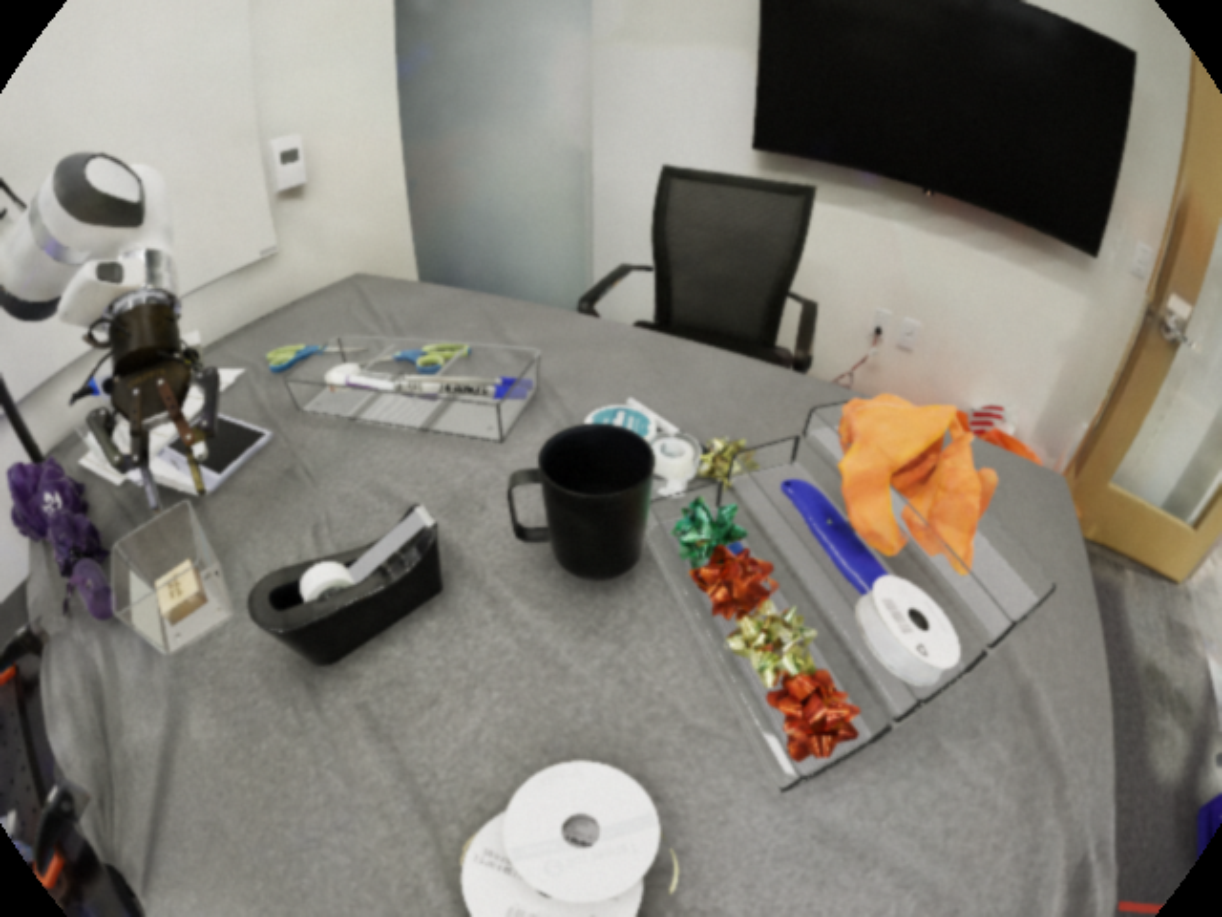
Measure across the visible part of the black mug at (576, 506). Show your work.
Actual size ≈ 11.6 cm
Opposite edges: (568, 573), (588, 424)
Size in the image = √((588 − 568)² + (573 − 424)²) = 150 px
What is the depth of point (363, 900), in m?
0.180
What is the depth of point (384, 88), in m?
0.892
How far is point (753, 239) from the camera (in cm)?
122.0
